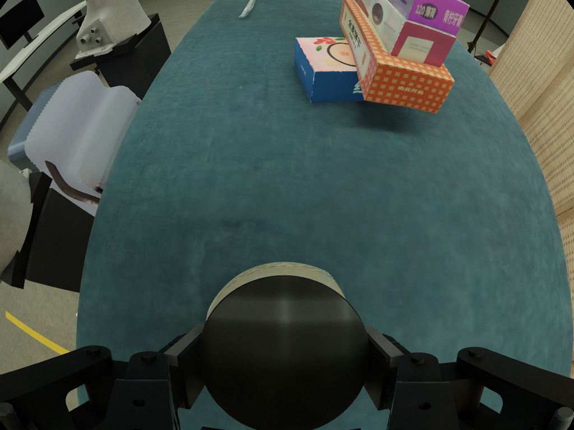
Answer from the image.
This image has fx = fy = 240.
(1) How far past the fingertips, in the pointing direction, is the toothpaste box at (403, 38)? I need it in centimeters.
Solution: Something like 3.9 cm.
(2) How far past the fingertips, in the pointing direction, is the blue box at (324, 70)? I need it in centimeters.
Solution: Approximately 11.3 cm.
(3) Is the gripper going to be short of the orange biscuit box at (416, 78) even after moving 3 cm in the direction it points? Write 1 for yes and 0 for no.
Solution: 1
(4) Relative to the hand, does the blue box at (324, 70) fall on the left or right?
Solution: It's right for the blue box at (324, 70).
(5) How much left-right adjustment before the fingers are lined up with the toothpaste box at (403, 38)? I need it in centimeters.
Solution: I'd say 10.7 cm right.
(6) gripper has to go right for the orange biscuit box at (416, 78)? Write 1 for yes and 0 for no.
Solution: 1
